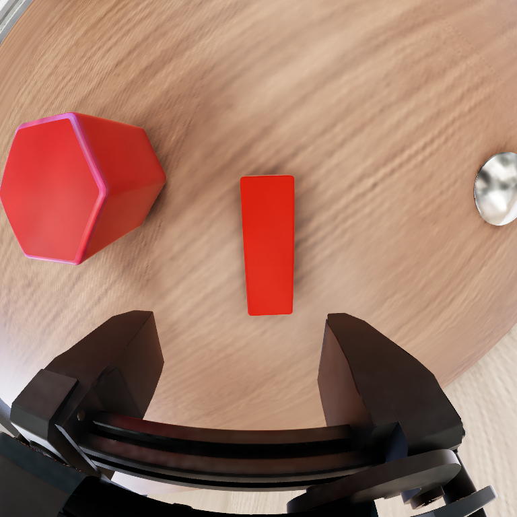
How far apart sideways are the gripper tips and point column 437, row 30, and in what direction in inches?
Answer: 3.2 right
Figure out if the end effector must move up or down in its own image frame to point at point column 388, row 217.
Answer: up
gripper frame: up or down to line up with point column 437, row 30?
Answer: up
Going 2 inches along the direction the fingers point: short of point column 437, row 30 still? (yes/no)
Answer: no
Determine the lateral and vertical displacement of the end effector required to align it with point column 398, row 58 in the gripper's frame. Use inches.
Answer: 2.3 right; 3.9 up
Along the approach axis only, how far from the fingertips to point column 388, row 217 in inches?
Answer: 0.9
